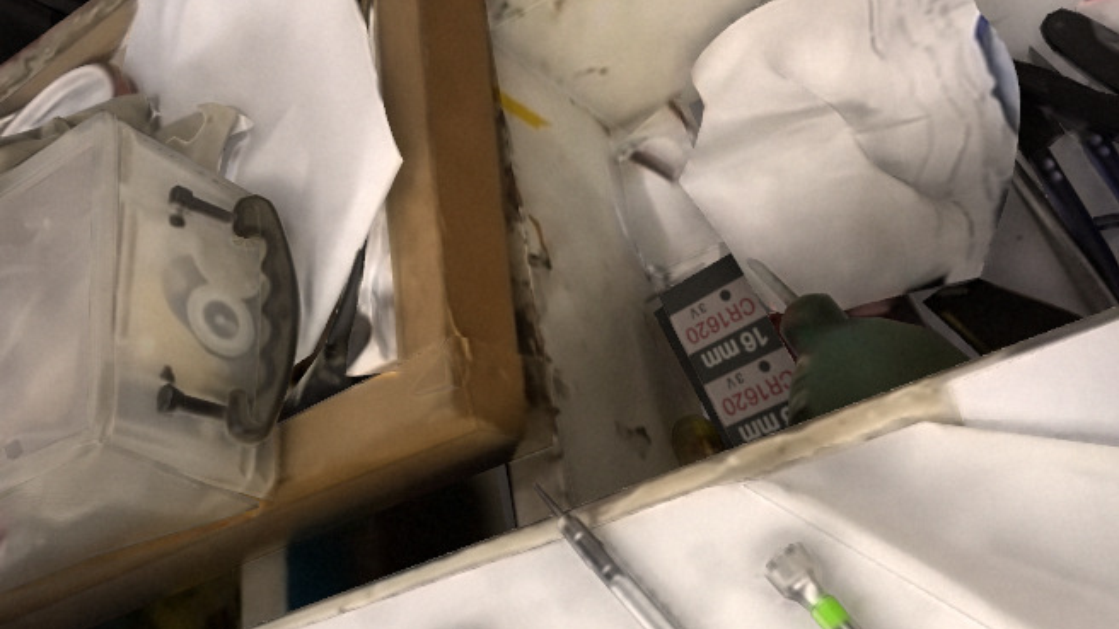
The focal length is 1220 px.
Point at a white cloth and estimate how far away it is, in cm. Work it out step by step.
Location: (875, 205)
Endpoints: (702, 212), (1016, 78)
Size in pixels = sqrt((1016 - 702)^2 + (212 - 78)^2) = 341 px
Real size: about 10.3 cm
Depth = focal length * real size / size in pixels = 1220 * 10.3 / 341 = 36.9 cm
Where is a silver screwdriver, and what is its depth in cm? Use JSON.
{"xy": [585, 539], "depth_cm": 20.5}
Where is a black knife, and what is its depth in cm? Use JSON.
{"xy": [1090, 46], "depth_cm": 36.2}
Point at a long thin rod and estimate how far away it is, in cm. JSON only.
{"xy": [1090, 268], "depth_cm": 34.2}
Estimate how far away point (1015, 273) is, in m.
0.358
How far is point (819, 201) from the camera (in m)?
0.363
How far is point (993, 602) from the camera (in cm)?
17.1
